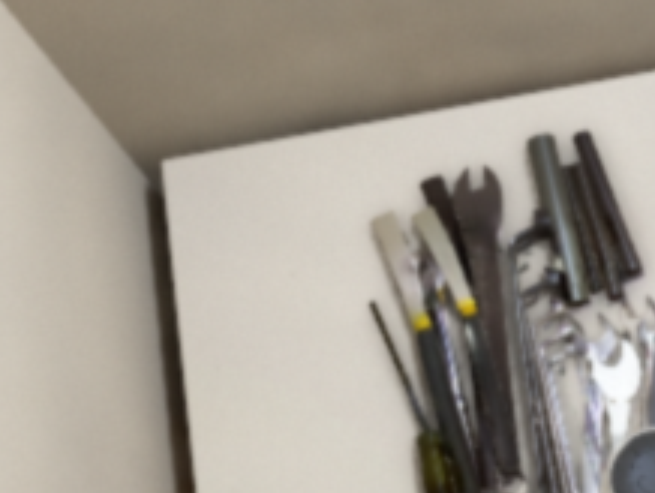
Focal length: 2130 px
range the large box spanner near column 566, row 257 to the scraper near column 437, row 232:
0.12 m
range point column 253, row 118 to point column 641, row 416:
0.45 m
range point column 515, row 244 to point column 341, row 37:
0.25 m
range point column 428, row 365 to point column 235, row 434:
0.19 m
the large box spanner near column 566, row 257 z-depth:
1.88 m
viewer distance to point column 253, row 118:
1.97 m
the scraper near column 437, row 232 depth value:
1.92 m
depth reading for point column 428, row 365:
1.87 m
